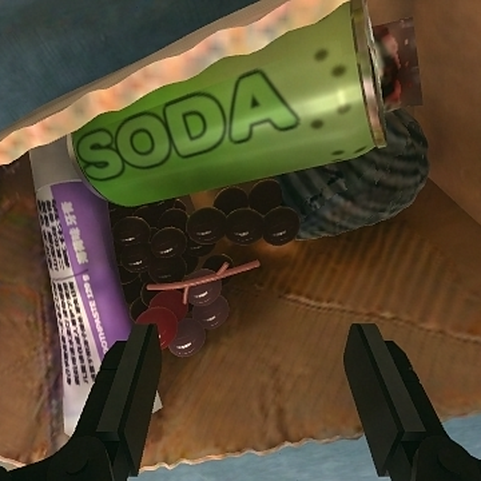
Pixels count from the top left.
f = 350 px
Q: For alignment with the point at column 190, row 210, is a rightward move of the end effector required? (Y/N)
A: N
Q: Hey, is the hand aimed at the point at column 116, row 283 to within about 1.3 in? (Y/N)
A: N
Q: Which side would I find the point at column 329, row 87 on relative to my fingers, left or right?
A: right
